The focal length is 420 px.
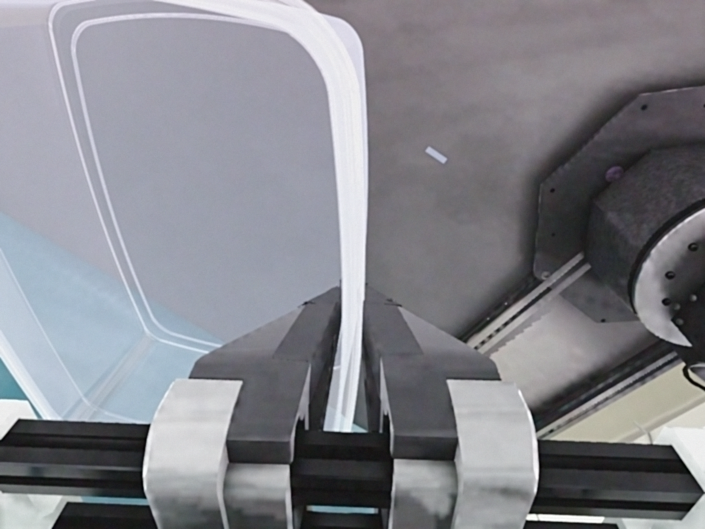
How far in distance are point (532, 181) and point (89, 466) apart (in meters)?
0.355

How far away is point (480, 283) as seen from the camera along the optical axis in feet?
1.338

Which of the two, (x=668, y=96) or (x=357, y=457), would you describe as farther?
(x=668, y=96)

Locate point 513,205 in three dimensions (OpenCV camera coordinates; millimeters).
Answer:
(138, -51, 364)

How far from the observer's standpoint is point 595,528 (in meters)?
0.099

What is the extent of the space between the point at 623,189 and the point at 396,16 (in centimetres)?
20.7

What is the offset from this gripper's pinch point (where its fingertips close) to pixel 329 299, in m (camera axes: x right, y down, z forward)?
(-0.007, 0.001, -0.019)

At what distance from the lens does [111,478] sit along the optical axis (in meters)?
0.078

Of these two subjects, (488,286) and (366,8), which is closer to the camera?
(366,8)

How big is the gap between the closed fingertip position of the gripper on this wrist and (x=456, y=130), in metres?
0.227

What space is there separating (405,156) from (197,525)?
316 mm

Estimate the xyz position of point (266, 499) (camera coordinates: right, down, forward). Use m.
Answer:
(-0.015, 0.040, 0.072)

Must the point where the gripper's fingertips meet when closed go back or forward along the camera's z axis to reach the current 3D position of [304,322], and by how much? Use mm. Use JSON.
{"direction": "back", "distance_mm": 45}

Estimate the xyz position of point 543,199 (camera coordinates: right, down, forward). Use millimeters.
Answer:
(153, -52, 338)

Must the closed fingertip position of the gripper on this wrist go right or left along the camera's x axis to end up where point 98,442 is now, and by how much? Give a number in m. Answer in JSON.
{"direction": "left", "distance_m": 0.049}

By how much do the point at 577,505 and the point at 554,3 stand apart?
0.318 metres

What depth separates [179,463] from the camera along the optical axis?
6.9 cm

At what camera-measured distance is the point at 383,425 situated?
0.089 m

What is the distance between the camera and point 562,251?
36.1 cm

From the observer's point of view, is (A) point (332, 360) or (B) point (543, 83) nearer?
(A) point (332, 360)

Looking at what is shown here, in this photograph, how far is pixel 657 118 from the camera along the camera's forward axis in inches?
11.77

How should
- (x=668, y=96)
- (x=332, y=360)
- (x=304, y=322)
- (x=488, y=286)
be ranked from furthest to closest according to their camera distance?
1. (x=488, y=286)
2. (x=668, y=96)
3. (x=332, y=360)
4. (x=304, y=322)

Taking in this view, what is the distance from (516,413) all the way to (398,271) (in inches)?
13.18

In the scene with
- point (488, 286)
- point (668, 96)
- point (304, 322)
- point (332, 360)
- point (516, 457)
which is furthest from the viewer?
point (488, 286)

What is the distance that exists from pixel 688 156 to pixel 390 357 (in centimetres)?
31.2

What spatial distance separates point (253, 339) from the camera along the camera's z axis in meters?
0.100

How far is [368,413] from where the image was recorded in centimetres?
12.4
